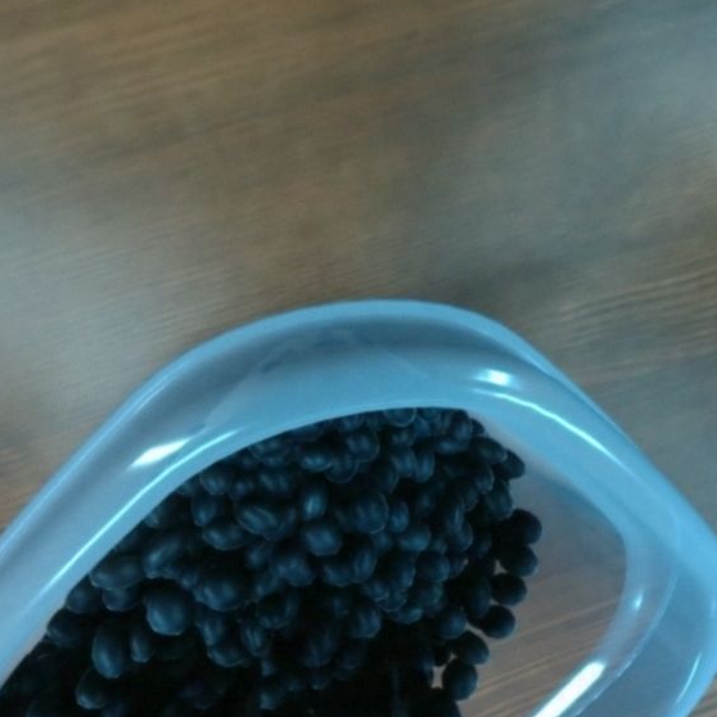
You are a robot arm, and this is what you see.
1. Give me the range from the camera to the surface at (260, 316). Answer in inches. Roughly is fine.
4 in.
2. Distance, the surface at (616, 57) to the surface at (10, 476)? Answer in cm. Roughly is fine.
21 cm.
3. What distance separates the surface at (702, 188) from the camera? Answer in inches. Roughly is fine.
5 in.
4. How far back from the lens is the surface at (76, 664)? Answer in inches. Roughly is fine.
3 in.
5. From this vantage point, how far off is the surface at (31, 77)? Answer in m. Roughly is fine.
0.08 m.
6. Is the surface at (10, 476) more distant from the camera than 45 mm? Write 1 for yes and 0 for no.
1
